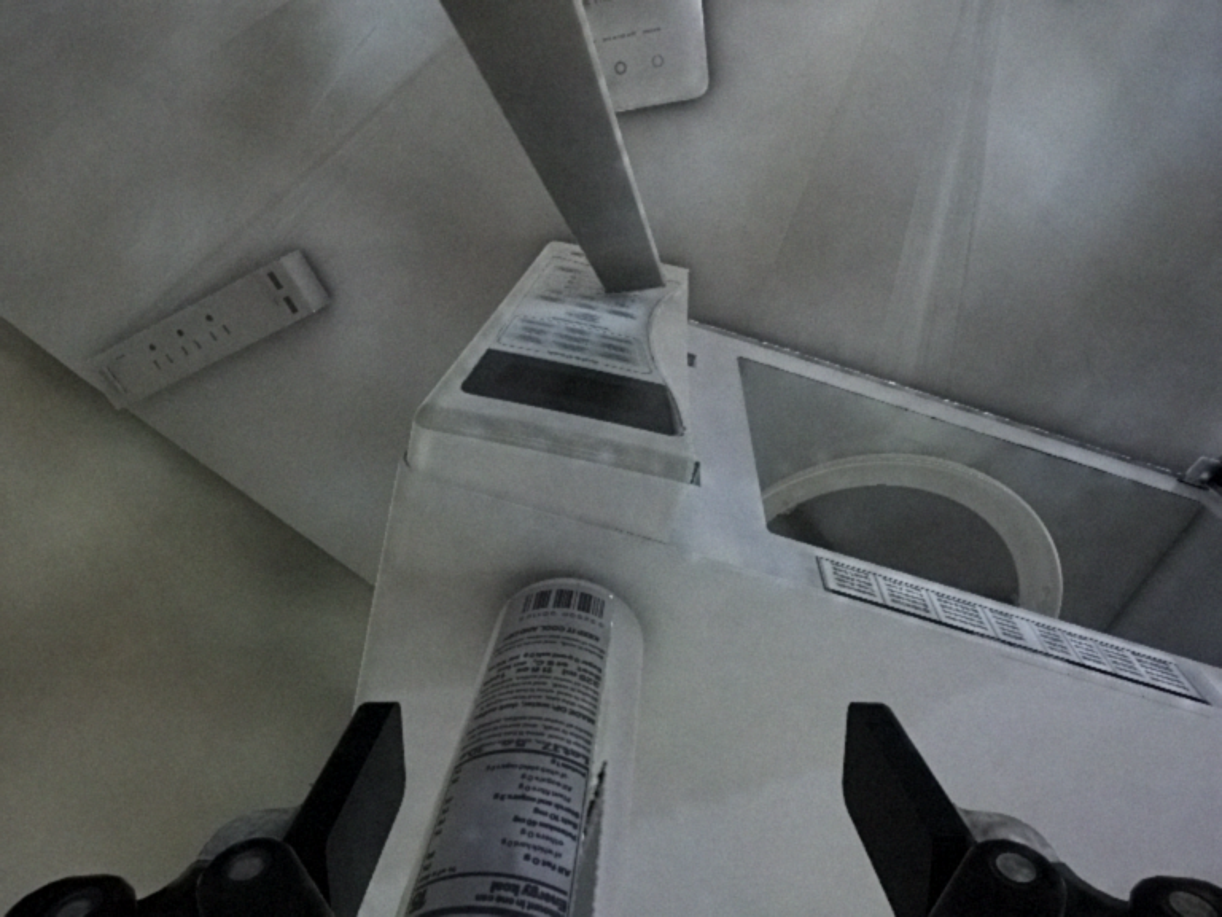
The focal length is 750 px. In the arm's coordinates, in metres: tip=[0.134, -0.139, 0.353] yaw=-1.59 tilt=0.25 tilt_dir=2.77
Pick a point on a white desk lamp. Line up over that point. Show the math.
White desk lamp: pixel (543, 97)
Where the gripper would land: (668, 255)
Error right in the image ≈ -0.037 m
Error up in the image ≈ 0.109 m
Image right, in the arm's axes = (cos(yaw), sin(yaw)) = (cos(-1.59), sin(-1.59)) = (-0.019, -1.000)
Image up, in the arm's axes = (-sin(yaw), cos(yaw)) = (1.000, -0.019)
Move = error right × image right + error up × image up = -0.037 × (-0.019, -1.000) + 0.109 × (1.000, -0.019) = (0.110, 0.035) m
Goal = tip + move = (0.134, -0.139) + (0.110, 0.035) = (0.244, -0.104) m
Distance to move = √(0.110² + 0.035²) = 0.115 m
Lined up already (within 0.02 m)? 0.115 ≥ 0.02, so no
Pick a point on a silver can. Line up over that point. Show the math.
Silver can: pixel (519, 804)
Where the gripper would land: (668, 255)
Error right in the image ≈ -0.027 m
Error up in the image ≈ -0.049 m
Image right, in the arm's axes = (cos(yaw), sin(yaw)) = (cos(-1.59), sin(-1.59)) = (-0.019, -1.000)
Image up, in the arm's axes = (-sin(yaw), cos(yaw)) = (1.000, -0.019)
Move = error right × image right + error up × image up = -0.027 × (-0.019, -1.000) + (-0.049) × (1.000, -0.019) = (-0.048, 0.028) m
Goal = tip + move = (0.134, -0.139) + (-0.048, 0.028) = (0.086, -0.111) m
Distance to move = √((-0.048)² + 0.028²) = 0.056 m
Lined up already (within 0.02 m)? 0.056 ≥ 0.02, so no
